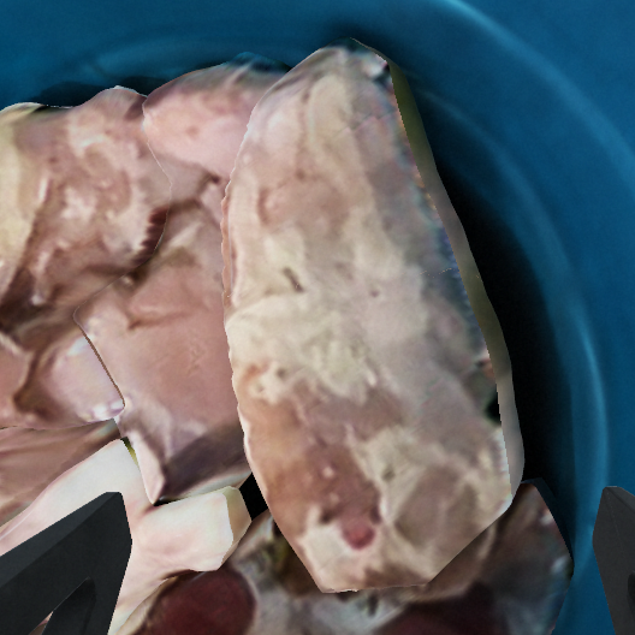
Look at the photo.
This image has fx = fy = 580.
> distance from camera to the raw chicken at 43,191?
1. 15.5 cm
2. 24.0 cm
2
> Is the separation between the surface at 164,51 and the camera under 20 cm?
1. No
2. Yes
1
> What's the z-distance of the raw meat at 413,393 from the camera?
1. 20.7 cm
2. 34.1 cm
1
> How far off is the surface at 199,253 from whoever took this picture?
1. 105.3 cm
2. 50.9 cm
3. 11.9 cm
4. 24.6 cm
4
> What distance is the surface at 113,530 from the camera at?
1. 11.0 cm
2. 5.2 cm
1
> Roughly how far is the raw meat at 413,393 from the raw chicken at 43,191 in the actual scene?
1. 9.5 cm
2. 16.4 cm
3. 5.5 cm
2
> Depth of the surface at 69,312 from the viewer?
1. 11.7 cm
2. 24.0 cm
2
